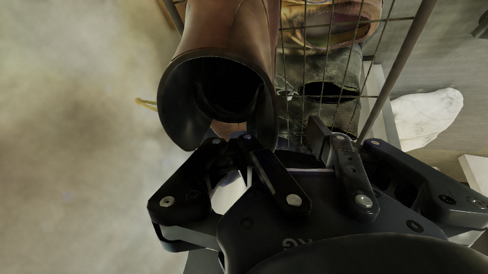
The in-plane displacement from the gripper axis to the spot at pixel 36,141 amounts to 38 cm left and 9 cm down.
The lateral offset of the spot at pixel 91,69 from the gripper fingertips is 35 cm left.
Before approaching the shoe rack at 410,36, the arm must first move 15 cm right and 7 cm up.
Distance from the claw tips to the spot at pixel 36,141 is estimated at 41 cm.
